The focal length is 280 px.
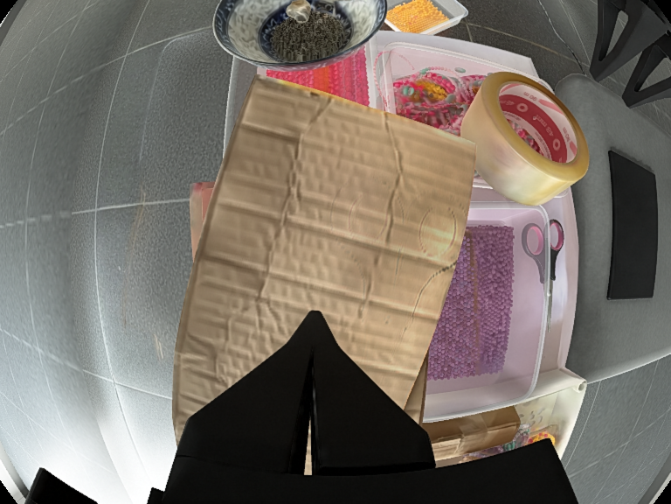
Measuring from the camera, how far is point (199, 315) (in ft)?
0.401

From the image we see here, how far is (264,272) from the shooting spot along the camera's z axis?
0.122 meters

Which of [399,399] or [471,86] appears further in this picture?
[471,86]

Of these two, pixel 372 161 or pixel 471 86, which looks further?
pixel 471 86

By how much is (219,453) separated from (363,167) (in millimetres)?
117

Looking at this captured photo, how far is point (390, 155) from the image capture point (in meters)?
0.121

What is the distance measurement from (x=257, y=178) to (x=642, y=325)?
552 millimetres

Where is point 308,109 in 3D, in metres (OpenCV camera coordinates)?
(-0.012, -0.066, 0.119)

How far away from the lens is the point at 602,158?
23.3 centimetres

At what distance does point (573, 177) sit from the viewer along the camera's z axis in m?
0.137

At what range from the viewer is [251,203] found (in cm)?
11.9

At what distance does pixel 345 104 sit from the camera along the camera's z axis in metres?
0.120

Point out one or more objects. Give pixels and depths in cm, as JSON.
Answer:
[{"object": "clear tape roll", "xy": [517, 164], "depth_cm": 14.8}]

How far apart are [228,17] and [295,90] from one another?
11.2 cm

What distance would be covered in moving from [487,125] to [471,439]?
255 millimetres

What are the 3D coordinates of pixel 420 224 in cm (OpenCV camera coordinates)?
(3.8, -1.2, 12.2)

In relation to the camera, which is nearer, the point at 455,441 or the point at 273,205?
the point at 273,205

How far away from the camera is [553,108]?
0.159 meters
